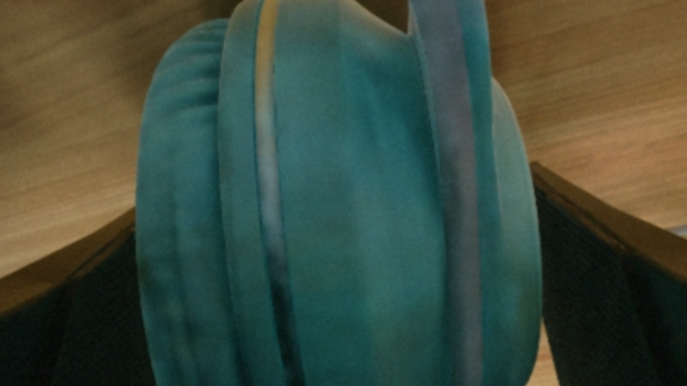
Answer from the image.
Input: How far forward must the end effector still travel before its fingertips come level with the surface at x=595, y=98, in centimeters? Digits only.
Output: 1
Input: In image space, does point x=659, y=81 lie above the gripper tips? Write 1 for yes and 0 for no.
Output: 1
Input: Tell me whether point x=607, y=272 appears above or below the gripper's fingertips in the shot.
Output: below
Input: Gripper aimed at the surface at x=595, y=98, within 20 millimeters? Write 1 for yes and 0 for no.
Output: 0
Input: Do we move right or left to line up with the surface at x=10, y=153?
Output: left
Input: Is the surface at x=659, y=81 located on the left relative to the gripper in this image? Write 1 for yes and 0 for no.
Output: 0
